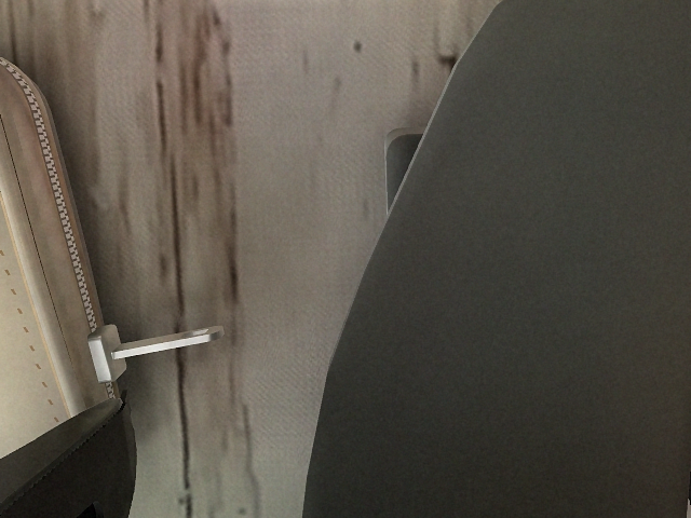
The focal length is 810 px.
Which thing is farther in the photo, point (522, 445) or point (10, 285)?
point (10, 285)

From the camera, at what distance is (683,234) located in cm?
10.0

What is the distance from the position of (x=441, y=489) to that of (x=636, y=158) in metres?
0.049

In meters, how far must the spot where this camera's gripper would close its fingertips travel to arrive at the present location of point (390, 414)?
0.032

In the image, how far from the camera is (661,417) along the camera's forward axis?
104mm

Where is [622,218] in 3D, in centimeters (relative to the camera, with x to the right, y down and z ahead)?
(3.4, -0.5, 10.0)

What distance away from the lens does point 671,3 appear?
95mm

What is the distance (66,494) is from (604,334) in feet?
0.239

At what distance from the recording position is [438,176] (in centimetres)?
10.0

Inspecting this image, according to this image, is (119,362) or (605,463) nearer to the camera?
(605,463)

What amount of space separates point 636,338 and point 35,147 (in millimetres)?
108

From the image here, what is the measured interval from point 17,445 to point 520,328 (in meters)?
0.102

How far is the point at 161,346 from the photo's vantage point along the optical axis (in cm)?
15.5

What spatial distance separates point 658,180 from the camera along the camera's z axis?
0.324 feet

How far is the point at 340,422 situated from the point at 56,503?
38 mm

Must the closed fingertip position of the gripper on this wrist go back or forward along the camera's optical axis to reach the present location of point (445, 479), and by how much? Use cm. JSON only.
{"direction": "back", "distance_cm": 3.0}

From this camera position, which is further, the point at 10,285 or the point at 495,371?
the point at 10,285

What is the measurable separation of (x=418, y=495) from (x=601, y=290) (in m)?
0.036

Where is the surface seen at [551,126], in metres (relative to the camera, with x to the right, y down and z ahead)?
(0.025, -0.016, 0.098)

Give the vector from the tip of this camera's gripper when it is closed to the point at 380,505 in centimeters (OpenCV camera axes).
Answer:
(-0.6, 0.4, -2.9)

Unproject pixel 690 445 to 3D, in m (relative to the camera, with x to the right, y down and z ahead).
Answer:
(0.045, 0.024, 0.105)

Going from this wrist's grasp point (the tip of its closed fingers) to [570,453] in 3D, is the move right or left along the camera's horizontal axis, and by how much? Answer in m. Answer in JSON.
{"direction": "right", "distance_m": 0.019}

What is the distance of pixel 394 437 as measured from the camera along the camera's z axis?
106mm

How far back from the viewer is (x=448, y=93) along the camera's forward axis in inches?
3.89

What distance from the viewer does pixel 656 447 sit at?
10.5 cm
